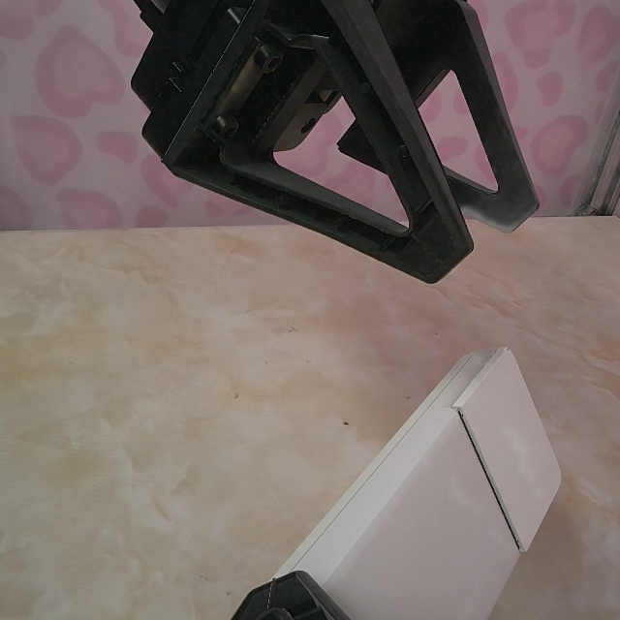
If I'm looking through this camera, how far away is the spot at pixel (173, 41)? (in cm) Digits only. 16.6
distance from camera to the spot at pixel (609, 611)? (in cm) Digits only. 27.4
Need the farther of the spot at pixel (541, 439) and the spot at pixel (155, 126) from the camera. spot at pixel (541, 439)
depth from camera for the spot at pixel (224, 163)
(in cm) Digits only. 16.2
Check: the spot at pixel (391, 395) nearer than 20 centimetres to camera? no
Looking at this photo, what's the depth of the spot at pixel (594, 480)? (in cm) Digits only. 34.0
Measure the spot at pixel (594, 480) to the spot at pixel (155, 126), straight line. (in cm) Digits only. 29.9
